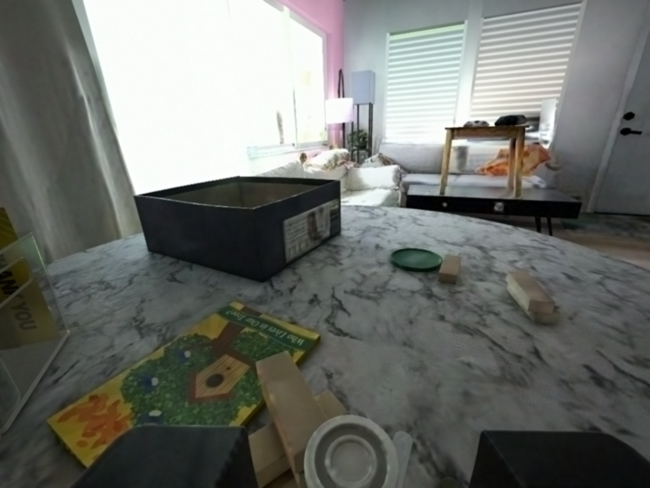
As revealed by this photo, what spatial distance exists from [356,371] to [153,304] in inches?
11.72

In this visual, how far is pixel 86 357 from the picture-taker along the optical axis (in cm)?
30.8

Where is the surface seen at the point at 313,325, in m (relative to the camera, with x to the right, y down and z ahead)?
(-0.014, 0.097, 0.346)

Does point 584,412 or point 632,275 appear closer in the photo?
point 584,412

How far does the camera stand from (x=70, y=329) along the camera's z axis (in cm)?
35.5

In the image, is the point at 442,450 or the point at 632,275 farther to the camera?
the point at 632,275

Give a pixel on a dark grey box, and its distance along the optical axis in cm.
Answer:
(186, 228), 49.6 cm

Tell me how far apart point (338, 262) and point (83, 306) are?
1.237 ft

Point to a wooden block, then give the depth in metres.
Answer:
(517, 283), 0.362 metres

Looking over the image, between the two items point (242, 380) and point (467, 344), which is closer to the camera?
point (242, 380)

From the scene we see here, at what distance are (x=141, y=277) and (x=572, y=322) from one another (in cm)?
60.7

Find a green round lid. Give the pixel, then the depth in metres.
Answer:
(411, 258), 0.501 metres

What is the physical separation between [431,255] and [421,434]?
34.0 centimetres

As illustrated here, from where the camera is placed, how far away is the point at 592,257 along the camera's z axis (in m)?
0.49

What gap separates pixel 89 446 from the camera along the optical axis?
0.21 meters

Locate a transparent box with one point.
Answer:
(31, 353)

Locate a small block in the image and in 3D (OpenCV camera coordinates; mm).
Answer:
(450, 262), at (198, 30, 457)

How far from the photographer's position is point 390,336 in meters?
0.32

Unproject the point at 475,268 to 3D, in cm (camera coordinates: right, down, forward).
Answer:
(24.3, 4.0, 47.0)

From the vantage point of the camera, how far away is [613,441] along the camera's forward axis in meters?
0.04

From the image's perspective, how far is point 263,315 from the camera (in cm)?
35.2

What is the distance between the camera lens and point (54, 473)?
0.20 m
